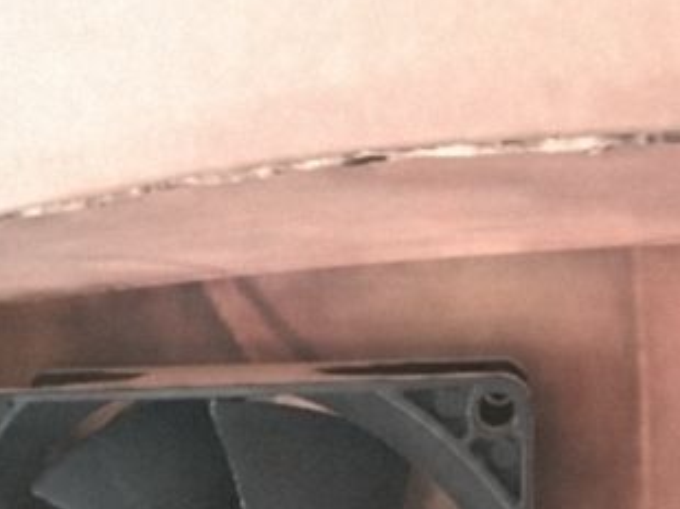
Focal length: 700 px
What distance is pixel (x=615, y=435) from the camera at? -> 10.2 centimetres
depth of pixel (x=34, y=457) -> 10.4 centimetres
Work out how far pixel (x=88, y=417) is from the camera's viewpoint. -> 10.4 centimetres
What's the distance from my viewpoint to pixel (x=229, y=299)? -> 11.8 centimetres
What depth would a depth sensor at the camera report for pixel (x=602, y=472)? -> 10.2 centimetres
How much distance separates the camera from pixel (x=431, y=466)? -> 8.8 centimetres
